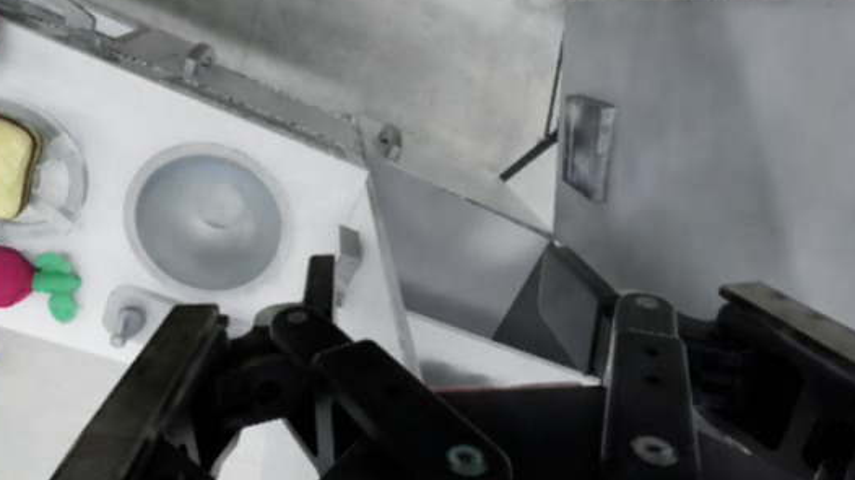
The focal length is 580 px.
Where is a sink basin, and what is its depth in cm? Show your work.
Position in the image: (182, 228)
Edges: (123, 220), (290, 220)
Size in the image = 290 - 123 = 167 px
Physical size ≈ 16.4 cm
Depth = focal length · physical size / size in the image = 580 · 16.4 / 167 = 57.0 cm
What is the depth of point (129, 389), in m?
0.09
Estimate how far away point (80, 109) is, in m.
0.52
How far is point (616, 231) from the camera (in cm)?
52.5
